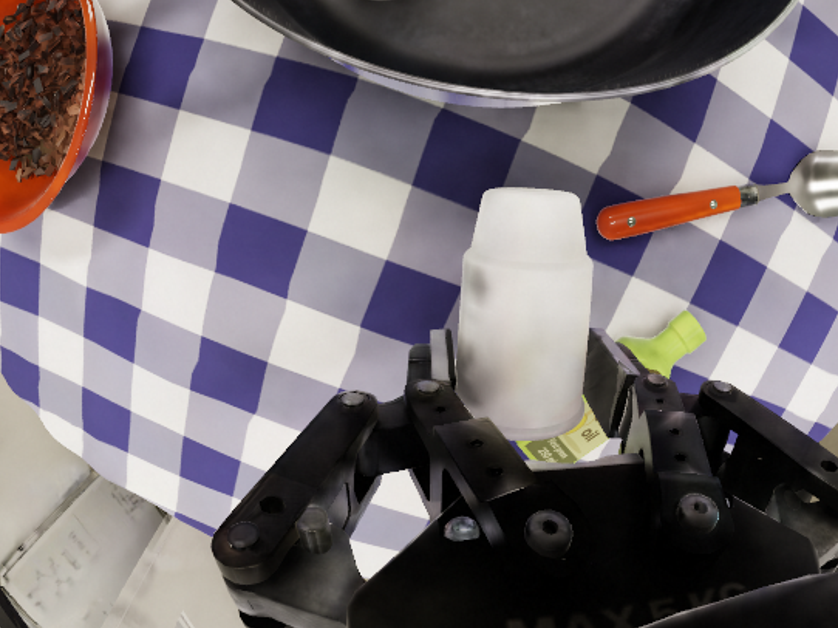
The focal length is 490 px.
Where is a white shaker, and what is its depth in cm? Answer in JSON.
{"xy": [535, 362], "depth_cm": 13.2}
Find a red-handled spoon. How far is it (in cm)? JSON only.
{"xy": [820, 177], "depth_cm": 22.3}
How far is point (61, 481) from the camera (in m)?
1.014
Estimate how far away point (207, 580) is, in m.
1.190
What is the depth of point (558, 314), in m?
0.130
